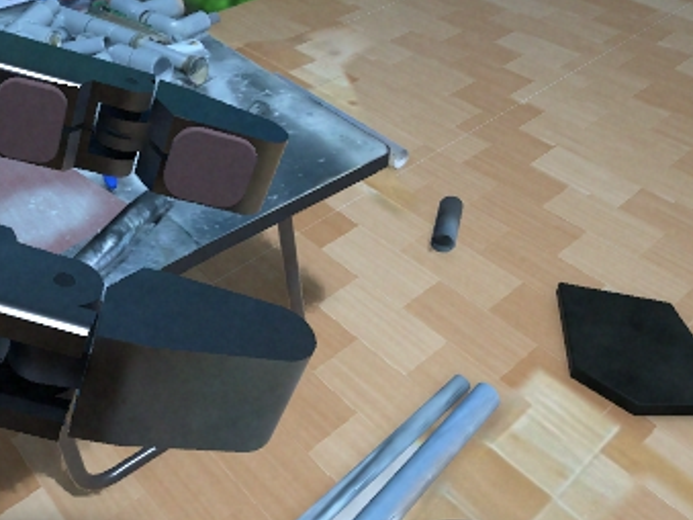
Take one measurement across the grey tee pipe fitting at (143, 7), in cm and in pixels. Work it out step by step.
True span ≈ 8.4 cm
Opposite edges: (112, 8), (183, 6)
Span in pixels = √((183 − 112)² + (8 − 6)²) = 71 px
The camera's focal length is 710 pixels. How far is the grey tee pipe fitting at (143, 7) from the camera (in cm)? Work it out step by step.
Distance from the camera = focal length × true span / span in pixels = 710 × 8.4 / 71 = 84.0 cm
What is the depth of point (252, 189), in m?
0.273
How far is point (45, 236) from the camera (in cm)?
56.5
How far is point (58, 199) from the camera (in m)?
0.601
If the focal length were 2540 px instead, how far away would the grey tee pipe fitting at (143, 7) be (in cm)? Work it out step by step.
Distance from the camera = focal length × true span / span in pixels = 2540 × 8.4 / 71 = 300.5 cm
